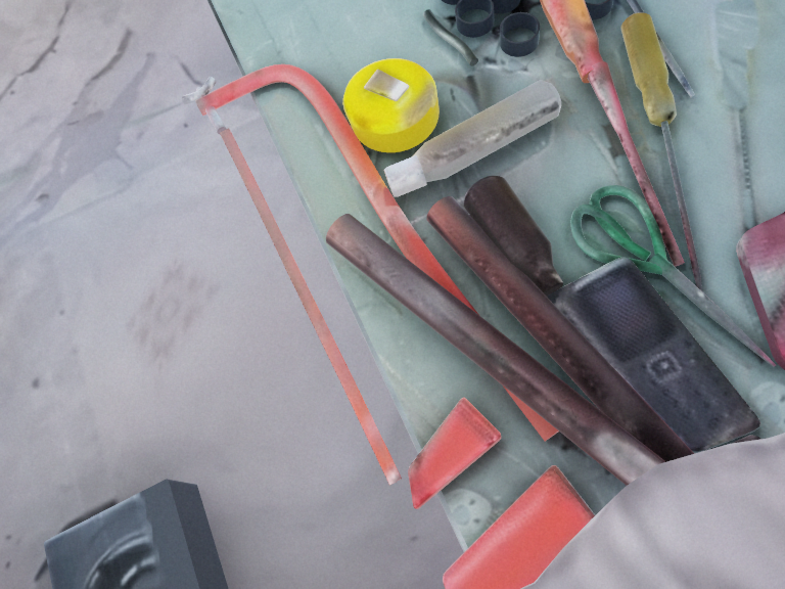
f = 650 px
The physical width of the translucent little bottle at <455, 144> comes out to 3 centimeters.
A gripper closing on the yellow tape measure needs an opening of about 7 centimeters.
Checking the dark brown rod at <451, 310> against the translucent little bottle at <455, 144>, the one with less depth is the dark brown rod.
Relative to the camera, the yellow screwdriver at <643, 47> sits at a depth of 45 centimeters.
